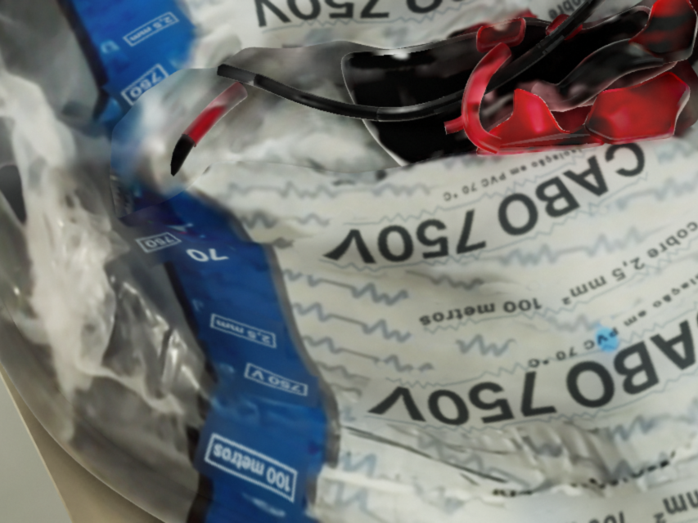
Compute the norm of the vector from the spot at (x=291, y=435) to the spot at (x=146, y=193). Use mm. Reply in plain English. Looks like 68mm.
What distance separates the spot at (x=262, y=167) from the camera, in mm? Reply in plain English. Close to 406mm.
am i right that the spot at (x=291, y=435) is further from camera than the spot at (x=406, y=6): No
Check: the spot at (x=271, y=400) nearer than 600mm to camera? Yes
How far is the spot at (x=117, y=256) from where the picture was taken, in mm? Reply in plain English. Around 368mm.
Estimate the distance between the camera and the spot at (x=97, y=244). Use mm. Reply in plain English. Around 368mm.
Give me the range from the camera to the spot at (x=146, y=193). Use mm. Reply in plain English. Looks like 396mm.
